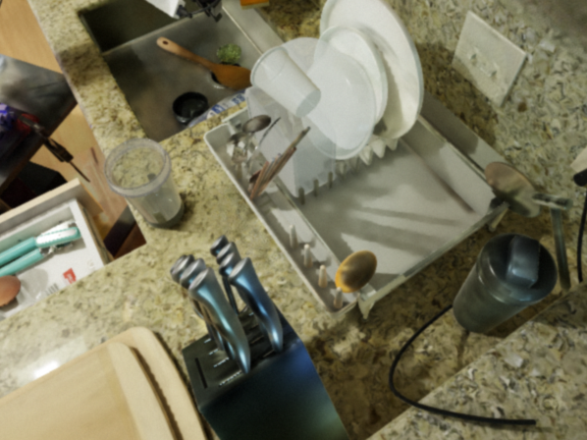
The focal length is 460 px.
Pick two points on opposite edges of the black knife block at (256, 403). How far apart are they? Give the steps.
Real span ≈ 12.8 cm
Edge pixels: (215, 433), (314, 364)
Apparent span = √((314 − 215)² + (433 − 364)²) = 121 px
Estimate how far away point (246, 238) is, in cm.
82.1
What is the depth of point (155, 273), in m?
0.795
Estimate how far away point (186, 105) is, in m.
1.198
